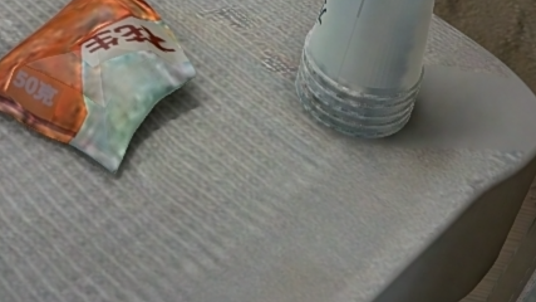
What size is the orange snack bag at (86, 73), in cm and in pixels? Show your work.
Physical size ≈ 8.3 cm
Endpoints: (35, 31), (142, 120)
Size in the image = √((142 − 35)² + (120 − 31)²) = 139 px
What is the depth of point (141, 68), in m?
0.53
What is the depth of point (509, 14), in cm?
88.9
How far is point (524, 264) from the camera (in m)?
1.08
